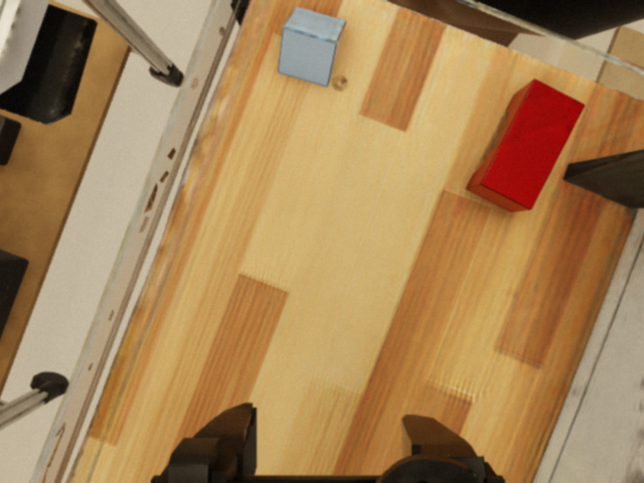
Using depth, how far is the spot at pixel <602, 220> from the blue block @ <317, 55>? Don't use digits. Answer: One hundred eighty-three millimetres
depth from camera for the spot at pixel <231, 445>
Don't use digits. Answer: One hundred fifty-two millimetres
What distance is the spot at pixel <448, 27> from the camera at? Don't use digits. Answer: Two hundred eighty-four millimetres
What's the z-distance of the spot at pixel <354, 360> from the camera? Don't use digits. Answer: Two hundred eighty-seven millimetres
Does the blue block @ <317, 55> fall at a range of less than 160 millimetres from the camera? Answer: No
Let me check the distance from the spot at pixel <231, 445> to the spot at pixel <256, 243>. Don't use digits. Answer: One hundred forty-nine millimetres
